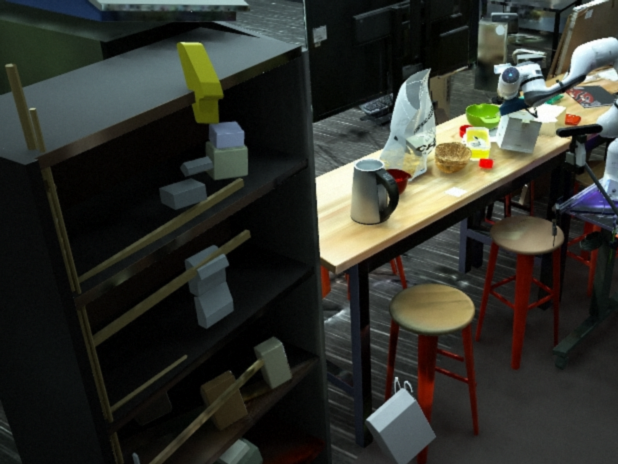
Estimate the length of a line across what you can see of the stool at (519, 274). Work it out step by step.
Physical size ≈ 72.8 cm
Endpoints: (514, 368), (523, 216)
Size in pixels = √((523 − 514)² + (368 − 216)²) = 152 px
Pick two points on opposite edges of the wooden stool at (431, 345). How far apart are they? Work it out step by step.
Physical size ≈ 51.0 cm
Endpoints: (431, 284), (431, 411)
Size in pixels = 411 − 284 = 127 px
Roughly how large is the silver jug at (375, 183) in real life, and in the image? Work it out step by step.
Physical size ≈ 25.2 cm
Endpoints: (373, 224), (377, 159)
Size in pixels = √((377 − 373)² + (224 − 159)²) = 65 px
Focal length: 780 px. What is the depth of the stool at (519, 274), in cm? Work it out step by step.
Distance = focal length × physical size ÷ size in pixels = 780 × 72.8 ÷ 152 = 373.6 cm
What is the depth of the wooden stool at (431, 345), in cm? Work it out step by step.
Distance = focal length × physical size ÷ size in pixels = 780 × 51.0 ÷ 127 = 313.2 cm
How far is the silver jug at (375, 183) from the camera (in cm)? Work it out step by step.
Distance = focal length × physical size ÷ size in pixels = 780 × 25.2 ÷ 65 = 302.4 cm
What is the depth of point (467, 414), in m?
3.465
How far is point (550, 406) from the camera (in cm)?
350.4
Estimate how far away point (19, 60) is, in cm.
233.1
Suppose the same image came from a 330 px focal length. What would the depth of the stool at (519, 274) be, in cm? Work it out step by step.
Distance = focal length × physical size ÷ size in pixels = 330 × 72.8 ÷ 152 = 158.1 cm
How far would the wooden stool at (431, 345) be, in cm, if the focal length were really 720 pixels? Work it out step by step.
Distance = focal length × physical size ÷ size in pixels = 720 × 51.0 ÷ 127 = 289.1 cm
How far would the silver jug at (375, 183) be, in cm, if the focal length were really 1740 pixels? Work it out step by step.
Distance = focal length × physical size ÷ size in pixels = 1740 × 25.2 ÷ 65 = 674.6 cm
